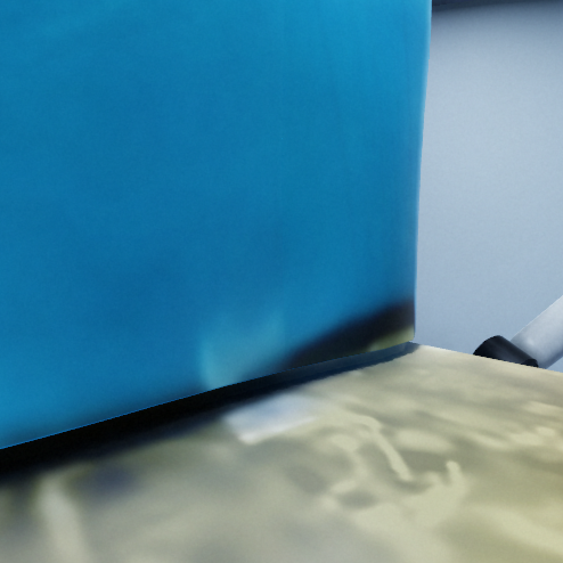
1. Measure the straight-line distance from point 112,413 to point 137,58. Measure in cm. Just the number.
11.6
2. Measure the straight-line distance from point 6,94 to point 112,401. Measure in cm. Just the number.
10.4
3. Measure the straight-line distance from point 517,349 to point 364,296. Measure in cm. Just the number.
27.6
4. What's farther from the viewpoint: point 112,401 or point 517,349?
point 517,349
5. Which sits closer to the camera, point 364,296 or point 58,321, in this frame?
point 58,321
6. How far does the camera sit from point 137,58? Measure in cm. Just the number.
11.9
